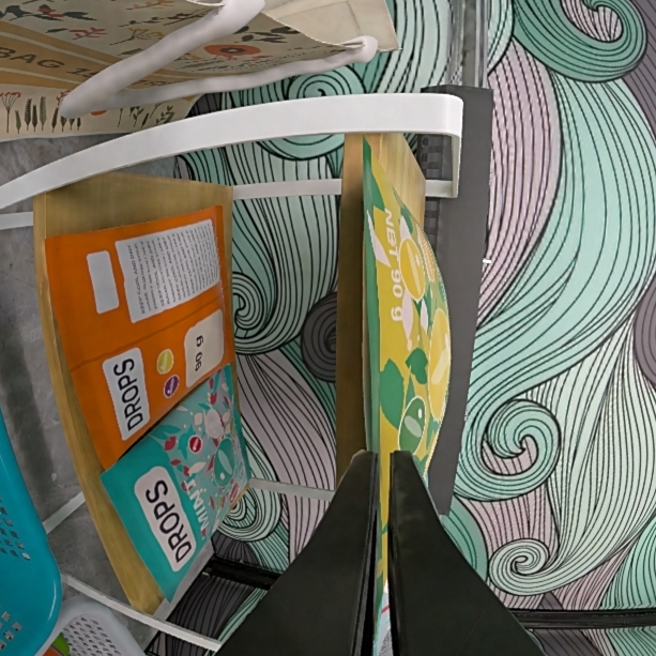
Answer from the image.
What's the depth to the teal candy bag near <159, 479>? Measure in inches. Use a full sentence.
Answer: The teal candy bag near <159, 479> has a depth from the camera of 9.5 in.
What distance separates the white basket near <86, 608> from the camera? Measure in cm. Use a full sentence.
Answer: In camera coordinates, the white basket near <86, 608> has a depth of 23.5 cm.
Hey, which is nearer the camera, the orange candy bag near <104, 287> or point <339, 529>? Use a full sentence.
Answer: Of the orange candy bag near <104, 287> and point <339, 529>, the one in front from the camera's view is point <339, 529>.
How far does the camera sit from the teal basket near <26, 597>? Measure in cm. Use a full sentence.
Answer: Seen from the camera, the teal basket near <26, 597> lies at a depth of 20.4 cm.
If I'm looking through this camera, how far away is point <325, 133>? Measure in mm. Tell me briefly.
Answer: The depth of point <325, 133> is 120 mm.
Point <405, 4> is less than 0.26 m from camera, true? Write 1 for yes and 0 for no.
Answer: 0
